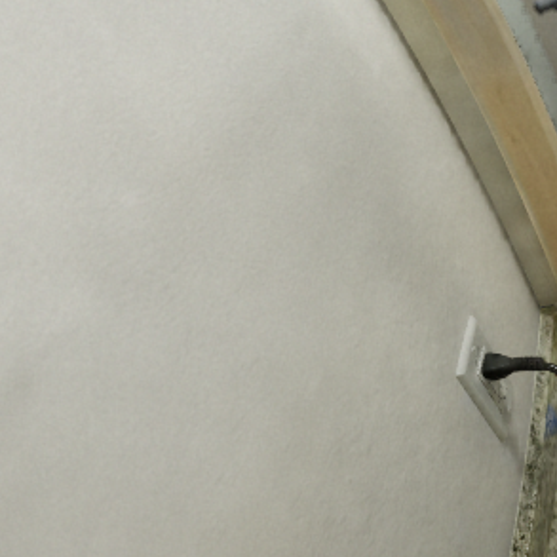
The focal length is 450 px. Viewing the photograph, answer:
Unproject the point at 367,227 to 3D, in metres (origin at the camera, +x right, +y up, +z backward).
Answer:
(0.059, 0.035, -0.300)

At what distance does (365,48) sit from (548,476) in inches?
19.13

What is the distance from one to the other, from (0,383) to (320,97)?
0.831 ft

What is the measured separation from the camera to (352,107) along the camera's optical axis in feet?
1.05

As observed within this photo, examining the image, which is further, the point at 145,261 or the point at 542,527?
the point at 542,527

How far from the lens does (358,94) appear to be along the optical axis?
330 millimetres

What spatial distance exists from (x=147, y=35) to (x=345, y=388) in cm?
21.6

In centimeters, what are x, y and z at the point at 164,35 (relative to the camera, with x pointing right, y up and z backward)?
(-6.6, 12.3, -21.0)

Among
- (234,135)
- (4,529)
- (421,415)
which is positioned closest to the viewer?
(4,529)

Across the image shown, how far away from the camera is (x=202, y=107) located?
22.1cm

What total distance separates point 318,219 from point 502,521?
1.092ft

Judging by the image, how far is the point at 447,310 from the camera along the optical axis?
0.36m

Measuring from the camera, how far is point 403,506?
0.846 feet

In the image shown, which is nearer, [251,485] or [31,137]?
[31,137]

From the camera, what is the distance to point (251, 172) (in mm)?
237

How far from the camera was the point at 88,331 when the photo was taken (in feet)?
0.53

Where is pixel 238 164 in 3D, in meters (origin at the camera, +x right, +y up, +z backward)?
(-0.022, 0.058, -0.231)

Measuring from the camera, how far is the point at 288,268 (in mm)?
240

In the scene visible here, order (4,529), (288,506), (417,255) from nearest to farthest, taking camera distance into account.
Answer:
(4,529) → (288,506) → (417,255)

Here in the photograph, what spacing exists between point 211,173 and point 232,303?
6.3 cm

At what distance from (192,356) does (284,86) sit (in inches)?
6.88

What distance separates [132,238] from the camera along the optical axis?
18.2 centimetres

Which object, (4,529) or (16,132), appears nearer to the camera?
(4,529)
